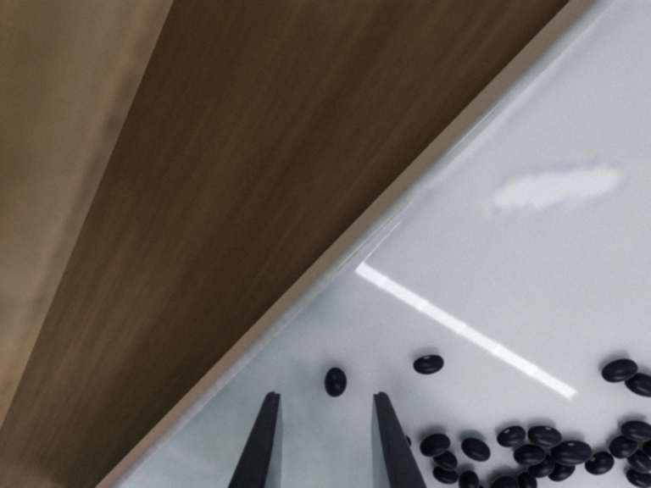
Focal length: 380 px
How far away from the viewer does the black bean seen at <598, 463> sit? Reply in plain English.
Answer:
Along the camera's viewing axis, the black bean seen at <598, 463> is 109 millimetres out.
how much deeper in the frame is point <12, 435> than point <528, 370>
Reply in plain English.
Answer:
Subtracting the depth of point <528, 370> from that of point <12, 435> gives 20 millimetres.
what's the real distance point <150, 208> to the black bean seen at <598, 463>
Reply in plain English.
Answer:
The straight-line distance between point <150, 208> and the black bean seen at <598, 463> is 142 millimetres.
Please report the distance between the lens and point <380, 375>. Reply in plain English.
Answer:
The z-distance from the camera to point <380, 375> is 104 millimetres.
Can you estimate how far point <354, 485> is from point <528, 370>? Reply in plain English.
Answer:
The direct distance between point <528, 370> and point <354, 485> works out to 66 millimetres.
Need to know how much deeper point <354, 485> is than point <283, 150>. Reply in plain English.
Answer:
Relative to the camera, point <354, 485> is deeper than point <283, 150> by 39 millimetres.
